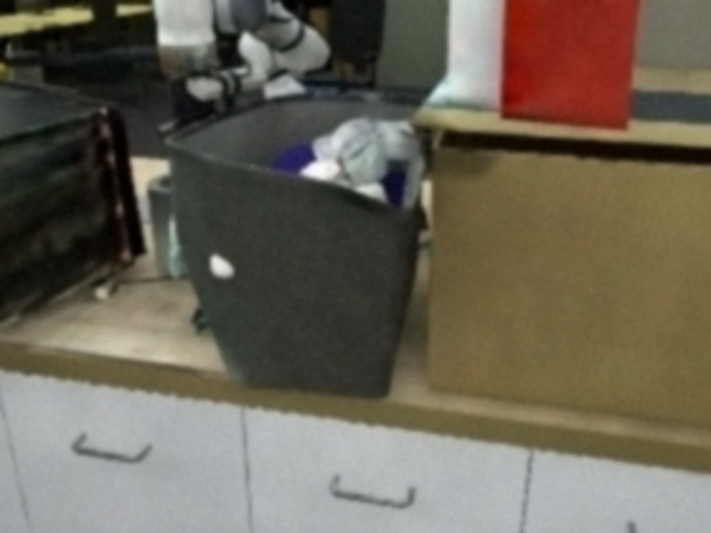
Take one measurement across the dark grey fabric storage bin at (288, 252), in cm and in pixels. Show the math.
Real size ≈ 42.7 cm
Edge pixels: (273, 388), (302, 94)
Apparent size = sqrt((302 - 273)^2 + (388 - 94)^2) = 295 px
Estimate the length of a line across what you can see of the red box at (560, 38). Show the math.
Real size ≈ 12.7 cm
Edge pixels: (503, 36), (634, 41)
Apparent size = sqrt((634 - 503)^2 + (41 - 36)^2) = 131 px
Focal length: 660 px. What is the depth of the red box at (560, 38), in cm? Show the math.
Depth = focal length * real size / apparent size = 660 * 12.7 / 131 = 64.0 cm
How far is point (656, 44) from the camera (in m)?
1.108
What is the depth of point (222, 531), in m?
0.955
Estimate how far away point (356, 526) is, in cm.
90.0
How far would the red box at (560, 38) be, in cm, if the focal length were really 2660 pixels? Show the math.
Depth = focal length * real size / apparent size = 2660 * 12.7 / 131 = 257.9 cm
